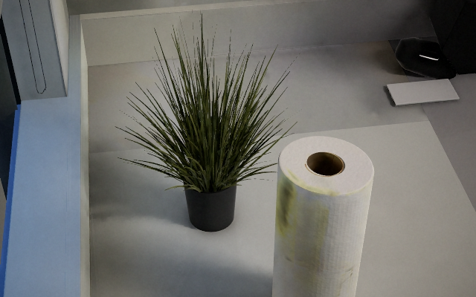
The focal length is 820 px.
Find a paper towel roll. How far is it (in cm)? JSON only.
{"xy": [310, 241], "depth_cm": 93.4}
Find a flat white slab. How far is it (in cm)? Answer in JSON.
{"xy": [406, 93], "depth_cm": 145.9}
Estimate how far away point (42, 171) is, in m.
1.171
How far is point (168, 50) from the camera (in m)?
1.542
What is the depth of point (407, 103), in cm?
144.0
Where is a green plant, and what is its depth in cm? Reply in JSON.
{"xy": [216, 157], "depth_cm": 111.7}
